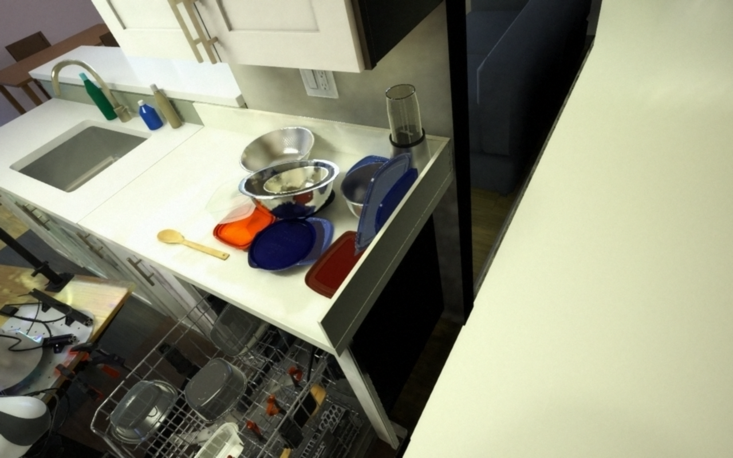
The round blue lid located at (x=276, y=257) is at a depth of 106 centimeters.
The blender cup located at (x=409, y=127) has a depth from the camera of 102 centimeters.
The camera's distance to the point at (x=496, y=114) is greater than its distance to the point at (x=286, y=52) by 119 centimeters.
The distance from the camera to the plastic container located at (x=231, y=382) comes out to 118 centimeters.
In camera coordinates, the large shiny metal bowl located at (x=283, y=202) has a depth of 104 centimeters.
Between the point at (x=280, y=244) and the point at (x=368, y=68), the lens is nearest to the point at (x=368, y=68).
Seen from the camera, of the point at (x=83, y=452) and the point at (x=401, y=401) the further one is the point at (x=401, y=401).
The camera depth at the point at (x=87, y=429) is 187 centimeters.
